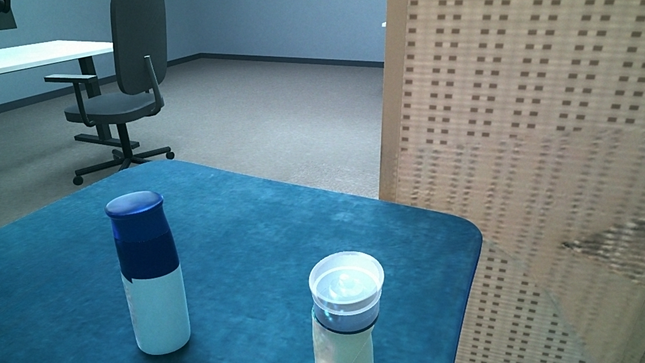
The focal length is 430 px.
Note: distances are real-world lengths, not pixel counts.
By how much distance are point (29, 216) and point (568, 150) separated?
0.857 meters

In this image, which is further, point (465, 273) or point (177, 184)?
point (177, 184)

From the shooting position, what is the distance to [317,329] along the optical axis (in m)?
0.319

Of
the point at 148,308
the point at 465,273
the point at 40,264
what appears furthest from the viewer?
the point at 40,264

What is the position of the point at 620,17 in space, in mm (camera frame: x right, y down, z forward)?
(384, -212, 550)

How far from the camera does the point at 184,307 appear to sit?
423 mm

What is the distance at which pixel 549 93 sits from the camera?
0.612m

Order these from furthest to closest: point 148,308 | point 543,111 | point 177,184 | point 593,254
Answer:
point 177,184
point 593,254
point 543,111
point 148,308

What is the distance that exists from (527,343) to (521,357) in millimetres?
40

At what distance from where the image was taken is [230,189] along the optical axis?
2.539 ft

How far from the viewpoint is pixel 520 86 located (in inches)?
24.40

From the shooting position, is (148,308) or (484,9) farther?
(484,9)

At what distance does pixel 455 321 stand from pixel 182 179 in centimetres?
56.4

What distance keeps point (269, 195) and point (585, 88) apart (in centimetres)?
50.9

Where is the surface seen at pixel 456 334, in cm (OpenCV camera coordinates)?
(14.3, 16.3, 45.3)

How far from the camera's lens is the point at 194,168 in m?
0.863

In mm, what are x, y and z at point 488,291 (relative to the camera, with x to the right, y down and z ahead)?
(304, 202, 781)

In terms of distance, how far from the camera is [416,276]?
21.27 inches

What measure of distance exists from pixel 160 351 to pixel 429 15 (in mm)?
553

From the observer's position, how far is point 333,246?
0.605 meters

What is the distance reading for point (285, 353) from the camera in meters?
0.433

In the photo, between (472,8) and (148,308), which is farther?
(472,8)

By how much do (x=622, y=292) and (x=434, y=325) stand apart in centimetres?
44.7
